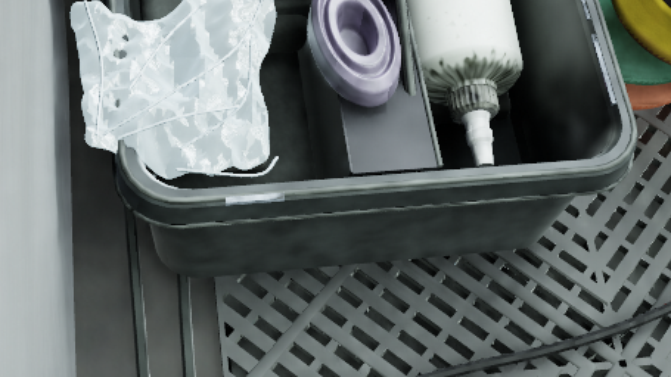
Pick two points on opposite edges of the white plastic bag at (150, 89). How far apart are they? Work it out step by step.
Real span ≈ 7.7 cm
Opposite edges: (82, 98), (257, 76)
Span in pixels = √((257 − 82)² + (98 − 76)²) = 176 px
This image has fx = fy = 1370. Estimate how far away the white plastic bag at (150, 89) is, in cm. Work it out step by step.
Distance from the camera = focal length × real span ÷ span in pixels = 1370 × 7.7 ÷ 176 = 59.9 cm
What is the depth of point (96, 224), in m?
0.695
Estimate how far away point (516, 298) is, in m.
0.703
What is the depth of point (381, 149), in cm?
60.5
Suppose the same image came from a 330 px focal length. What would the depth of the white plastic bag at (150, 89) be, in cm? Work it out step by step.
Distance from the camera = focal length × real span ÷ span in pixels = 330 × 7.7 ÷ 176 = 14.4 cm
